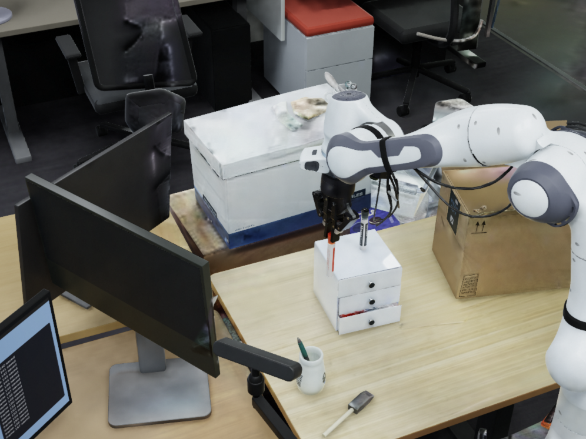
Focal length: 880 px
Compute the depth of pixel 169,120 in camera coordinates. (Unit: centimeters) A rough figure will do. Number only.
233
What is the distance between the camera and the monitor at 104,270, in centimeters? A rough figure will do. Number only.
195
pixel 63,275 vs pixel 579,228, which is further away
pixel 63,275
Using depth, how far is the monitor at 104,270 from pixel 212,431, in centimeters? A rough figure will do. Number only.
45
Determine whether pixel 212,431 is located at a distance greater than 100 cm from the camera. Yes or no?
Yes.
